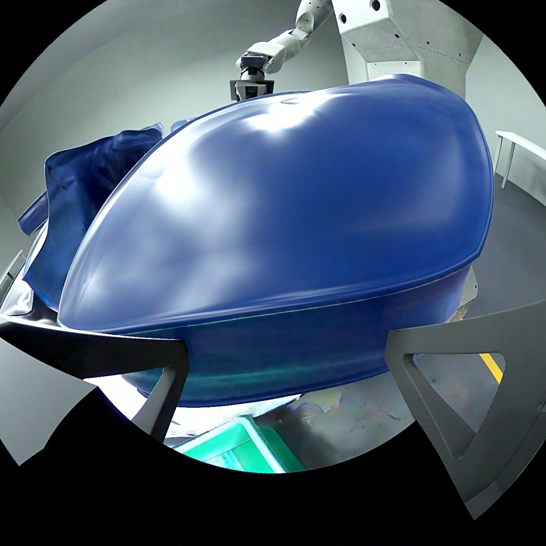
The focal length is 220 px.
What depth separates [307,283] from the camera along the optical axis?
7.9cm

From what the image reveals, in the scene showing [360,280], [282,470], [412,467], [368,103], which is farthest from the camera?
[282,470]

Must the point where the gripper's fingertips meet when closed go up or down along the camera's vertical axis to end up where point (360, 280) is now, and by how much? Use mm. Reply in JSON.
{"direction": "up", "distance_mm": 32}

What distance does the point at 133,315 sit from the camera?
0.269 feet

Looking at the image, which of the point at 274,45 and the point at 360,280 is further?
the point at 274,45

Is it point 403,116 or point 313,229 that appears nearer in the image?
point 313,229

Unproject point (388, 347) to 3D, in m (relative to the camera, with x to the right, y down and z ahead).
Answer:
(0.052, 0.033, 0.085)

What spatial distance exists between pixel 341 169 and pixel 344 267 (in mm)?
57

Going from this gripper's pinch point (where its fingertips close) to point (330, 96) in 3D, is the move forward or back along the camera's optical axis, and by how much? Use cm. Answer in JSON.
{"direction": "forward", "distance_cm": 6.3}

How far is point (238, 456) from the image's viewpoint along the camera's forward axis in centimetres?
68.7

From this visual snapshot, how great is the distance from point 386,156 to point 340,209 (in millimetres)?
55

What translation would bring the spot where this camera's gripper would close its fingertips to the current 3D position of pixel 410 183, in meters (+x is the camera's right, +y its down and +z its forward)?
(0.065, -0.081, 0.005)

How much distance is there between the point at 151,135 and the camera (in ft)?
1.111

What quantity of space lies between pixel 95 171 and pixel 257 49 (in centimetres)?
55.6

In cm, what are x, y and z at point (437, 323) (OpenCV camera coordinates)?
(8.5, 2.6, 9.0)

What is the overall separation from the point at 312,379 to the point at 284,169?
12.1 centimetres

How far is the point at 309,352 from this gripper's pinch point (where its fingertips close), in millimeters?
11

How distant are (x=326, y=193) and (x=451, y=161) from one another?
3.47 inches

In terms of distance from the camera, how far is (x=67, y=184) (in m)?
0.160

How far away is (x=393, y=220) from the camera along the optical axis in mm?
86

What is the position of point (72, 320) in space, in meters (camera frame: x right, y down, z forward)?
(-0.118, 0.028, 0.089)

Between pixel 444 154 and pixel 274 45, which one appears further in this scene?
pixel 274 45

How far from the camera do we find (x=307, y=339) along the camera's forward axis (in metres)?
0.089

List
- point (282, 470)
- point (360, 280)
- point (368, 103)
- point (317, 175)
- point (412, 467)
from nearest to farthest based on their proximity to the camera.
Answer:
1. point (412, 467)
2. point (360, 280)
3. point (317, 175)
4. point (368, 103)
5. point (282, 470)

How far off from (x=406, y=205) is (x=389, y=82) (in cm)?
20.9

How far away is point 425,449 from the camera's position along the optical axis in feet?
0.032

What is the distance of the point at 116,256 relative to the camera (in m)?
0.104
